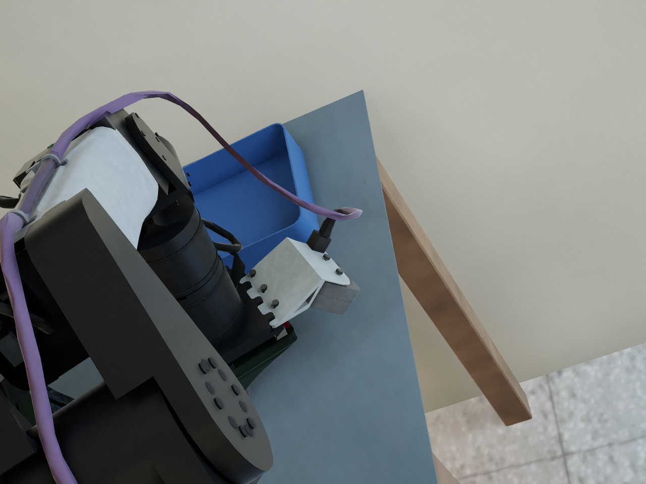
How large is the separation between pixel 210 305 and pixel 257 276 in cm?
7.2

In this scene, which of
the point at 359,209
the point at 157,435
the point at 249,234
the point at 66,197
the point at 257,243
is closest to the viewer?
the point at 157,435

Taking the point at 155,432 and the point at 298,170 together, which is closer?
the point at 155,432

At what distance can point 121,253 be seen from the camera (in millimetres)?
340

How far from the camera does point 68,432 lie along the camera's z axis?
0.335 m

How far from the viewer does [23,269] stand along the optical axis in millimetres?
353

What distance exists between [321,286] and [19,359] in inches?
12.63

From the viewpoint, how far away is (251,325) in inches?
25.71

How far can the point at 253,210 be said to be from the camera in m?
0.845

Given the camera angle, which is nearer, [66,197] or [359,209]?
[66,197]

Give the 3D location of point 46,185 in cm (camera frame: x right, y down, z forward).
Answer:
(-13.0, -2.6, 43.4)

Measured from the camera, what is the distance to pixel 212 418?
1.054ft

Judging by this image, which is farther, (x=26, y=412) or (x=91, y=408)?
(x=26, y=412)

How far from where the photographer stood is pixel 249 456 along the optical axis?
334 mm

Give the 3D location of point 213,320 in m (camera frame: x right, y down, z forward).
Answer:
(-0.075, 0.054, 0.631)

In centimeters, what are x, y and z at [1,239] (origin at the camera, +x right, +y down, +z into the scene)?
(-12.0, -0.1, 34.7)

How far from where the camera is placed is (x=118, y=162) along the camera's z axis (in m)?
0.496

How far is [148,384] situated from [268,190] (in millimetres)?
531

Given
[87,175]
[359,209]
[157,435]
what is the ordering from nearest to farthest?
[157,435] → [87,175] → [359,209]

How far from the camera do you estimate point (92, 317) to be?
32.7 cm

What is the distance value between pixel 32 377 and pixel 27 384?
0.155 ft

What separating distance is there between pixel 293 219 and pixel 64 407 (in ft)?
1.566

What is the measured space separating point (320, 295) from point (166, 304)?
0.315 metres
